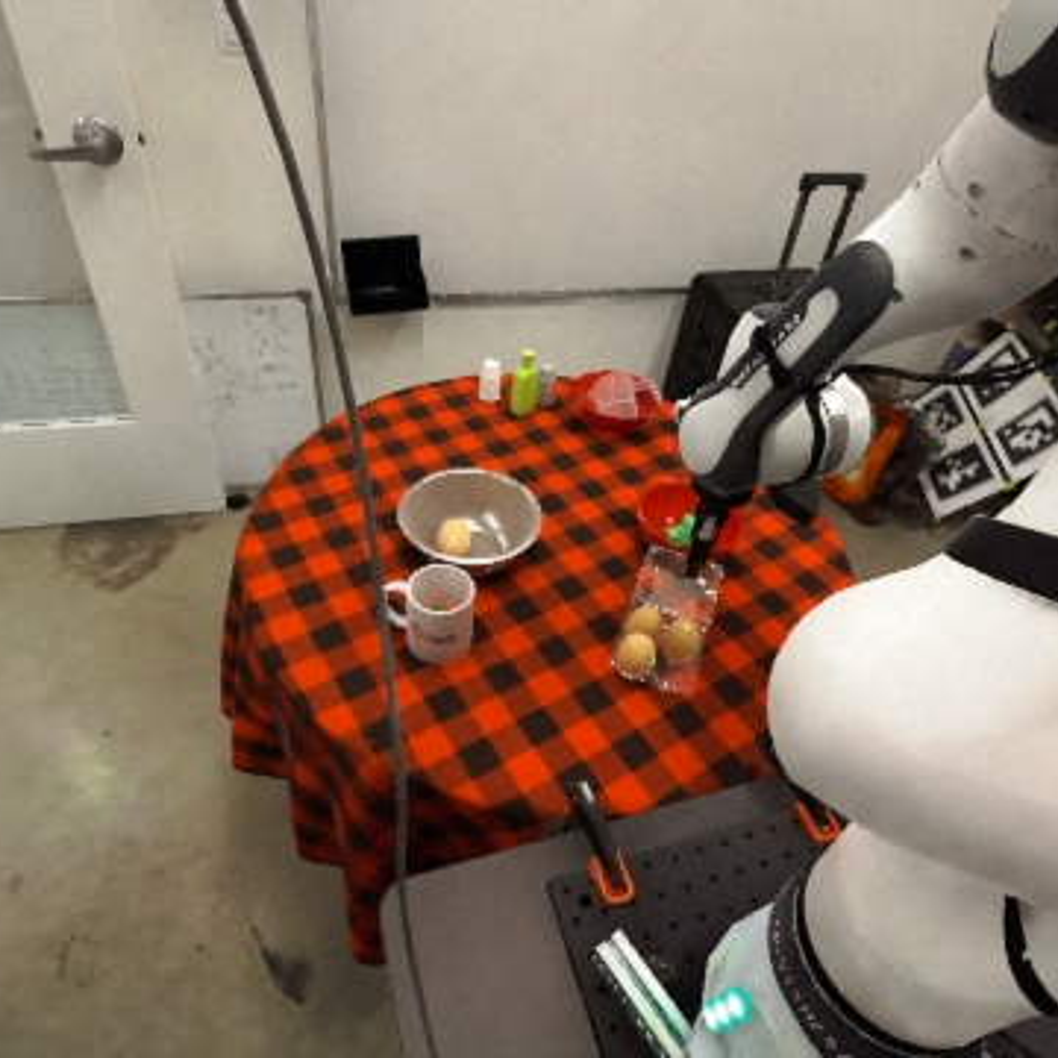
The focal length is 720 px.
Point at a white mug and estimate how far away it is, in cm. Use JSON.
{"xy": [439, 583], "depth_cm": 91.7}
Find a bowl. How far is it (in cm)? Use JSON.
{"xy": [448, 495], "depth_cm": 108.0}
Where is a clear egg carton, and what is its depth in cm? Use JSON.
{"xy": [665, 595], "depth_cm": 100.8}
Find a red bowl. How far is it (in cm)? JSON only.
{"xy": [589, 415], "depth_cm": 127.6}
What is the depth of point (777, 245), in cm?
221.2
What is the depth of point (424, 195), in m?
1.847
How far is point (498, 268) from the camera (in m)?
2.031
